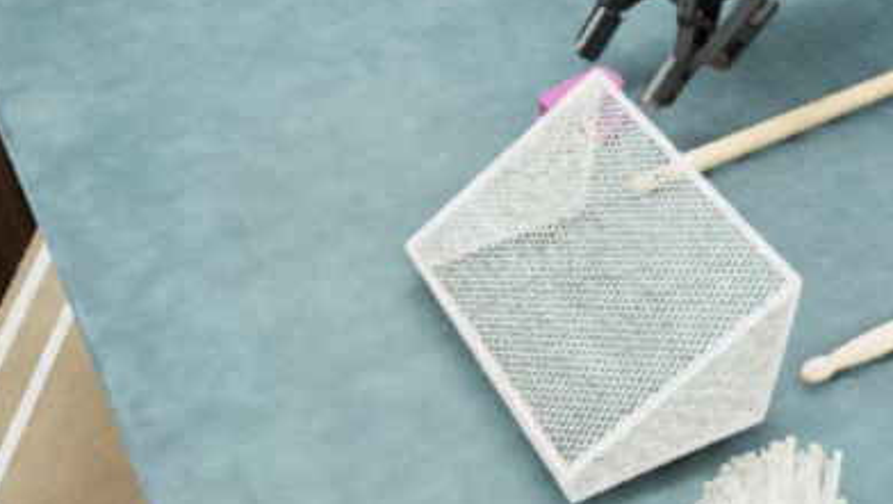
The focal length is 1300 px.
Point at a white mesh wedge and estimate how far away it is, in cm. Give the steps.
Location: (488, 181)
Endpoints: (483, 171), (727, 435)
Size in pixels = sqrt((727 - 483)^2 + (435 - 171)^2) = 359 px
True size: about 21.5 cm
Distance from the camera = focal length * true size / size in pixels = 1300 * 21.5 / 359 = 77.9 cm
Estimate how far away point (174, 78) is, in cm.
100.4
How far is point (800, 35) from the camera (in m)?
0.985
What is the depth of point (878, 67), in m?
0.953
